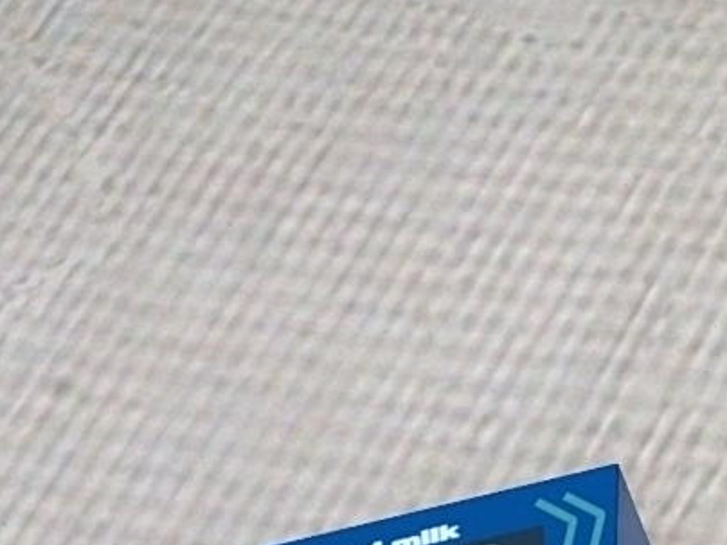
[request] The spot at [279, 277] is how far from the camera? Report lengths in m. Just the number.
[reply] 1.23
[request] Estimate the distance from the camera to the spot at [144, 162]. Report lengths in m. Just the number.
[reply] 1.30
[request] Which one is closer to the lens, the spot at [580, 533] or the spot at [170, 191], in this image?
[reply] spot at [580, 533]
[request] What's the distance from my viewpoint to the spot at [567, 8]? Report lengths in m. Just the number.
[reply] 1.29
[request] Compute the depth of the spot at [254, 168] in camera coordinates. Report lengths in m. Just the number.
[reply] 1.28
